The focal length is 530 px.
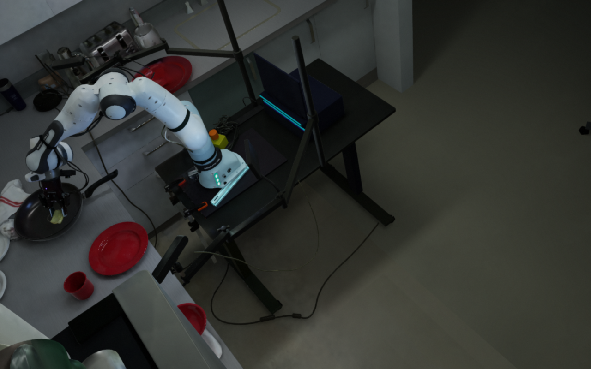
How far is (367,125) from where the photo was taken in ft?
8.135

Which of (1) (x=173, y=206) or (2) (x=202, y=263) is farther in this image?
(1) (x=173, y=206)

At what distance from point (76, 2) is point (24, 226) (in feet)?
3.602

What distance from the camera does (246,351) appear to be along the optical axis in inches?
109.94

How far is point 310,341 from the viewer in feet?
9.055

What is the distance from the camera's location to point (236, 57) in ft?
8.069

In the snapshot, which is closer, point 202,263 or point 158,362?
point 158,362

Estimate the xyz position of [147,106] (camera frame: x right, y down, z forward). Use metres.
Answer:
(-0.549, -0.291, 1.962)

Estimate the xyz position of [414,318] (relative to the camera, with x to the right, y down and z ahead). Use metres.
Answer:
(0.619, 0.694, 2.735)

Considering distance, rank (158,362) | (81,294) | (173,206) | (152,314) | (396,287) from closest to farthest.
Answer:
(158,362), (152,314), (81,294), (396,287), (173,206)

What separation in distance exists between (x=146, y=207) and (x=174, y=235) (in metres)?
0.285

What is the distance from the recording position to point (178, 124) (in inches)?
80.51

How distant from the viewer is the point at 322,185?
11.142ft

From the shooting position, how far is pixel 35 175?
6.954ft

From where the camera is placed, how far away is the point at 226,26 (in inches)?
91.78

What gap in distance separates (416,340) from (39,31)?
101.80 inches

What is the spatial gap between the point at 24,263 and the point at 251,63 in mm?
1588
